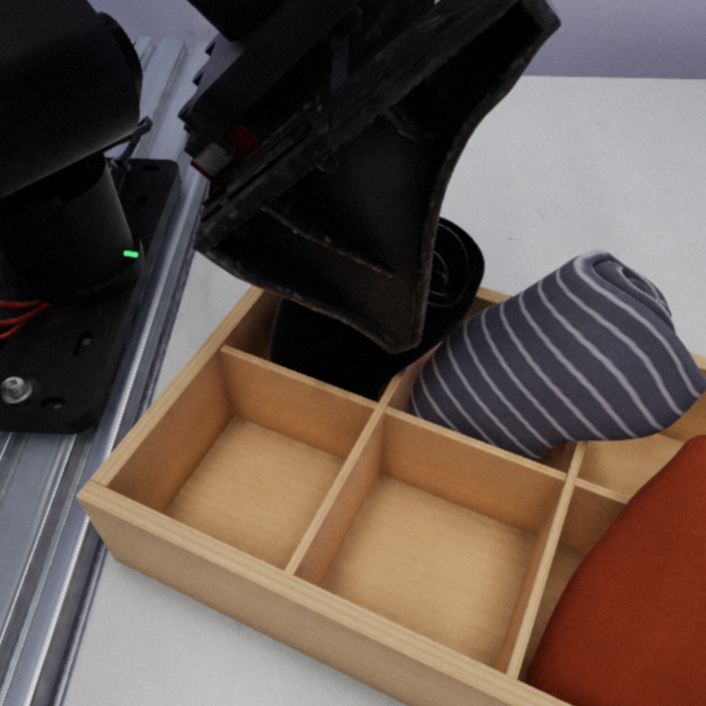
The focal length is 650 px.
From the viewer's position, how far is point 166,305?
365 mm

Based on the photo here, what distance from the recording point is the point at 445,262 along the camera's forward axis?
27.3cm

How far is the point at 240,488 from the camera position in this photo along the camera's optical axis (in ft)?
0.920

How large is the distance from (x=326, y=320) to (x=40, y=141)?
0.127 meters

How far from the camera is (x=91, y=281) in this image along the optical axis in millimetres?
328

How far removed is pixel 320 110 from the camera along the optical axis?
150mm

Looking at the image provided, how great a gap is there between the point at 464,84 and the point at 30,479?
0.801 feet

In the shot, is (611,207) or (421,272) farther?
(611,207)

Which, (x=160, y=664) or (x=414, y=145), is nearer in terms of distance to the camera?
(x=414, y=145)

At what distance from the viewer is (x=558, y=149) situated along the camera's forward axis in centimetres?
45.2

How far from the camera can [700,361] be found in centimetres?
26.2

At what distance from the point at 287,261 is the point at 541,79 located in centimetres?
40.9

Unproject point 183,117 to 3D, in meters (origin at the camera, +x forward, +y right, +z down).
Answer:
(0.173, -0.044, -0.062)

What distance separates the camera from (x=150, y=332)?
1.125 ft

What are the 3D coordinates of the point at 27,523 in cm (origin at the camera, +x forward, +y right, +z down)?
(27.3, -13.4, 7.1)

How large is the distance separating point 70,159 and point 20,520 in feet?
0.493

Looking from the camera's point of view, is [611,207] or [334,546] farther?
[611,207]
